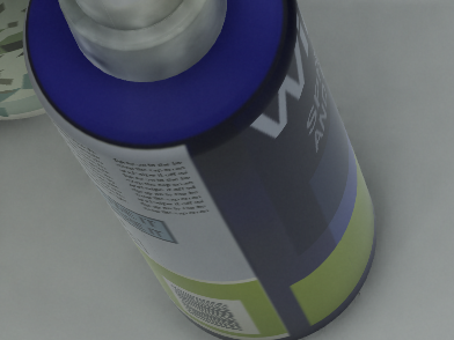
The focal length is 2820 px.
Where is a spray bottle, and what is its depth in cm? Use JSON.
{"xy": [214, 220], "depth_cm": 54.0}
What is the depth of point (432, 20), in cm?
65.0
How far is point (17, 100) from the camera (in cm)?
63.8
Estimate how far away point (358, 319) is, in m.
0.631
